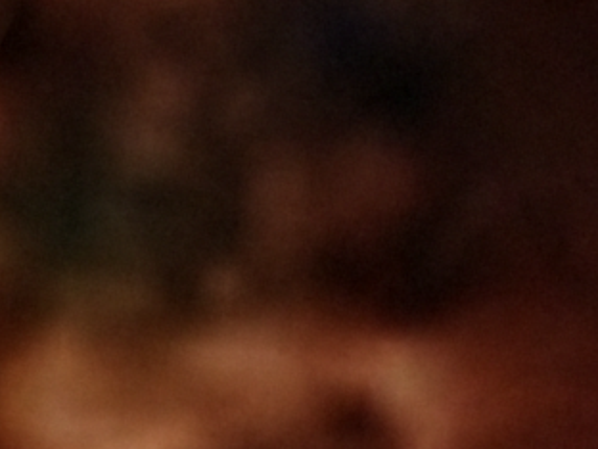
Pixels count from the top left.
Based on this photo, what's the distance between the red bag at (x=248, y=269) and the surface at (x=230, y=110)? Reply in plain English.
Roughly 1.4 cm in a straight line.
what's the real distance the surface at (x=263, y=329) to the surface at (x=583, y=284)
Reply in plain English.
Approximately 2.8 cm.
What's the z-distance of the red bag at (x=248, y=269) from the camera? Reply in plain English.
8.7 cm, roughly.
Depth of the surface at (x=263, y=329) from the viewer? Reply in plain English.
8.8 cm, roughly.
What's the distance to the surface at (x=324, y=156) from the camera position? Reply in plain English.
Around 8.4 cm.
What distance separates the surface at (x=324, y=156) from the surface at (x=91, y=116)? Reply in plain English.
Somewhere around 2.0 cm.
How far does the camera sit from the surface at (x=230, y=110)? Reply in plain English.
That's 8.5 cm.
